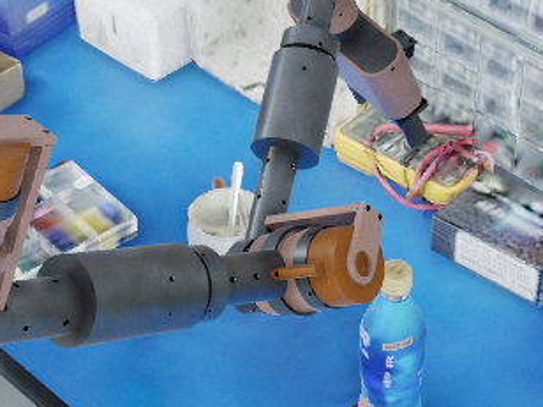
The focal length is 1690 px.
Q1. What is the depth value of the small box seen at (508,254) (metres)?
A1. Around 1.7 meters.

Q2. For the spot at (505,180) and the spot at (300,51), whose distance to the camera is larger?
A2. The spot at (505,180).

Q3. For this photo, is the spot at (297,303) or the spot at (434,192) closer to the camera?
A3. The spot at (297,303).

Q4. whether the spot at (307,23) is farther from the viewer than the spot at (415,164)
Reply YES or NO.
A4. NO.

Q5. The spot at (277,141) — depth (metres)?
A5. Around 1.4 meters.

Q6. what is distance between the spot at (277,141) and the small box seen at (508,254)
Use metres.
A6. Around 0.4 meters.

